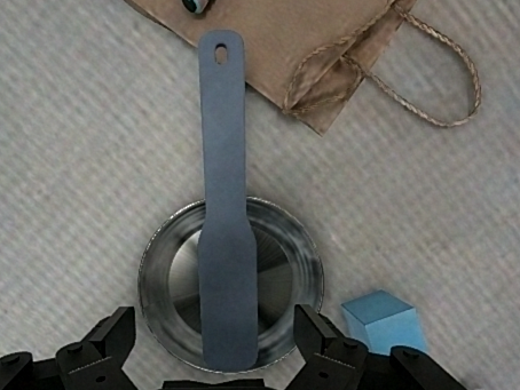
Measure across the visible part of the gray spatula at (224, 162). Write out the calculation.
Real size ≈ 20.3 cm
Edges: (221, 29), (229, 370)
Size in the image = √((229 - 221)² + (370 - 29)²) = 341 px
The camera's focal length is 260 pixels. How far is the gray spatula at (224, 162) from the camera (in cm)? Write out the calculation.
Depth = focal length · real size / size in the image = 260 · 20.3 / 341 = 15.5 cm
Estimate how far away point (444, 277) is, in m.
0.21
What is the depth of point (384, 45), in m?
0.18
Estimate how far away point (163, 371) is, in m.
0.21
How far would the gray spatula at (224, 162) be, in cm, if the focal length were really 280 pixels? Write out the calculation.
Depth = focal length · real size / size in the image = 280 · 20.3 / 341 = 16.7 cm
